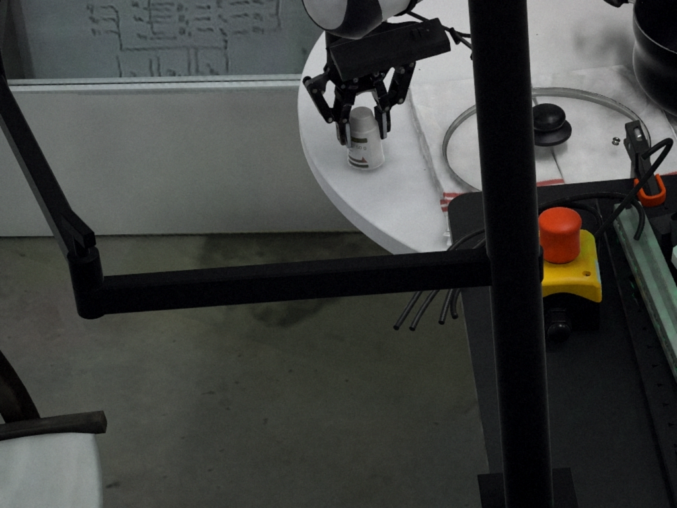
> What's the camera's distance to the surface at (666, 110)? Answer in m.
2.25
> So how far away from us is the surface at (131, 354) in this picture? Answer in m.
3.07
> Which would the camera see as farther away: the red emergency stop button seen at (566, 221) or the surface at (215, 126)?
surface at (215, 126)
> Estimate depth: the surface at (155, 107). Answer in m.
3.18
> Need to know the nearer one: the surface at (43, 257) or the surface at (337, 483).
surface at (337, 483)
